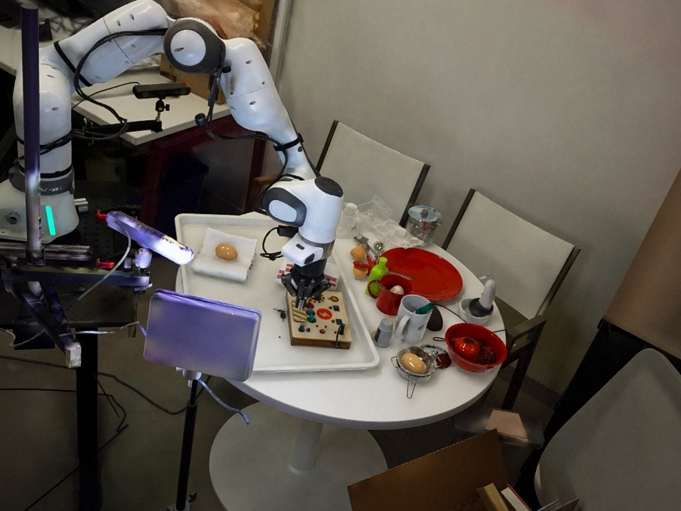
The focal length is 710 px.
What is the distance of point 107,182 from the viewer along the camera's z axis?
77.43 inches

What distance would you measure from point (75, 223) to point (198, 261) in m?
0.341

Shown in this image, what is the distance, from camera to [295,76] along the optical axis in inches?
117.15

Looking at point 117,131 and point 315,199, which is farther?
point 117,131

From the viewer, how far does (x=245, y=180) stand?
3367 millimetres

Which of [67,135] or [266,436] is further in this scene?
[266,436]

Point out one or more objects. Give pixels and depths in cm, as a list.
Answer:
- printed mug (408,332): 182.9 cm
- folded white towel (241,268): 190.1 cm
- clear egg carton (378,220): 229.7 cm
- grey tapered container (385,332): 178.7 cm

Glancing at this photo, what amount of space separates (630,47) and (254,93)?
4.338 ft

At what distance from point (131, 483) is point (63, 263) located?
87.9cm

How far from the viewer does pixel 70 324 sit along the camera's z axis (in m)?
1.493

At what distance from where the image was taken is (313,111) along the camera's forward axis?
2988mm

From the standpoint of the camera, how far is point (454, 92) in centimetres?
259.2

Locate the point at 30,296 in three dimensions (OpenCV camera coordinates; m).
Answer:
(-0.559, 0.074, 1.284)

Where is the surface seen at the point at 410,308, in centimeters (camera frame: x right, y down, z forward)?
(18.6, 14.0, 188.3)

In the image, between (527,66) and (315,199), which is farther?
(527,66)

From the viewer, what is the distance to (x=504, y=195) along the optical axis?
103.55 inches

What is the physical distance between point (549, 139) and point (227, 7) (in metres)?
1.270

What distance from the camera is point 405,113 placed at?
2.740 metres
